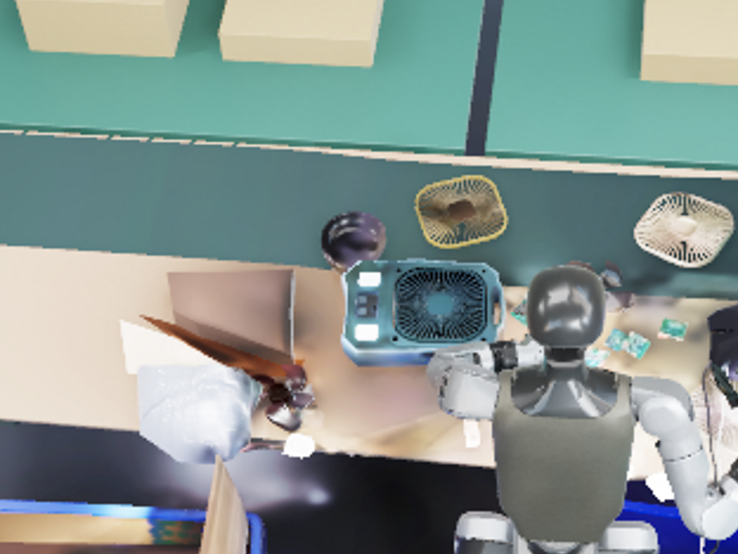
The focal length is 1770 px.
viewer distance to the thin brown sheet @ (221, 356): 3.08 m
the blue grey fan @ (452, 301) → the tan fan grille @ (684, 230) length: 0.45 m
the tan fan grille @ (684, 230) depth from viewpoint: 3.19 m
the thin brown sheet @ (221, 356) to the surface at (251, 311) dist: 0.10 m
distance from the surface at (566, 510) to the surface at (611, 396): 0.22 m
camera depth of the surface at (706, 20): 3.43 m
the blue grey fan @ (452, 301) range from camera: 3.07 m
the surface at (138, 370) camera distance: 3.03 m
